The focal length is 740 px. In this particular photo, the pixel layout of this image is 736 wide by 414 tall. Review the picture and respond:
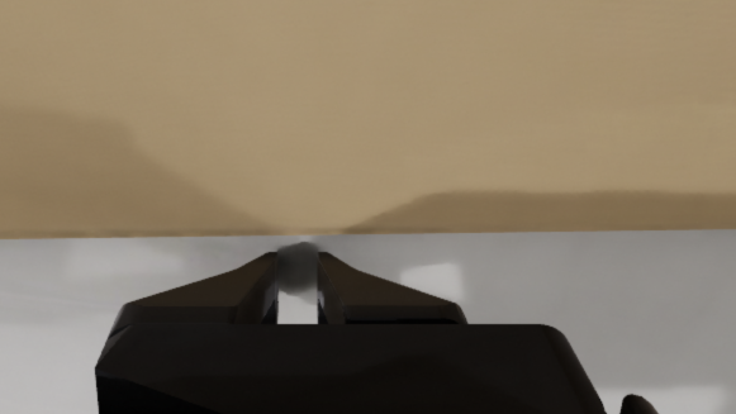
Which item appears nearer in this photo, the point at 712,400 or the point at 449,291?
the point at 449,291

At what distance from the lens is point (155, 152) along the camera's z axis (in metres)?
0.162

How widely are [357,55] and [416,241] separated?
0.057m

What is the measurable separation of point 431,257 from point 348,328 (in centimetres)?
8.4

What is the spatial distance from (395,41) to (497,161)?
3.9cm

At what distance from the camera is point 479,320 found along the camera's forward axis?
210 millimetres

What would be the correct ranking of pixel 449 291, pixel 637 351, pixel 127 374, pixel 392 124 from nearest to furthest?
pixel 127 374
pixel 392 124
pixel 449 291
pixel 637 351

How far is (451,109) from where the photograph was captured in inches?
6.28

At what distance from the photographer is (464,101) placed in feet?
0.520

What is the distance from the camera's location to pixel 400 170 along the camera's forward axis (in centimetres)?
16.9

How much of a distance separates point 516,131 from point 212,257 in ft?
0.269

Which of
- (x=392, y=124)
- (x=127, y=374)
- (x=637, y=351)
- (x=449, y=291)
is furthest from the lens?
(x=637, y=351)

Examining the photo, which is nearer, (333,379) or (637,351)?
(333,379)

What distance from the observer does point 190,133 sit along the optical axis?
0.522 ft

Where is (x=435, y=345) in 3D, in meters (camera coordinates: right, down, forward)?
(0.010, 0.020, 0.110)

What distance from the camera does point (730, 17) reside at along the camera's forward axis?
0.492ft

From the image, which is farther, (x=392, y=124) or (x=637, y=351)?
(x=637, y=351)

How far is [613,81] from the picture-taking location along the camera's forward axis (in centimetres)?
15.8

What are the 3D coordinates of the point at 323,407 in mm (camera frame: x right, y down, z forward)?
(-6, 27, 100)

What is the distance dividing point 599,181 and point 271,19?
8.5cm

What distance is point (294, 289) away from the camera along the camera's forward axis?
0.648 ft

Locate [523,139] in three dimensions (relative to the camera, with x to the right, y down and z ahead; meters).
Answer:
(0.034, -0.015, 0.166)

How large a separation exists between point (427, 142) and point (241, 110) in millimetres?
42
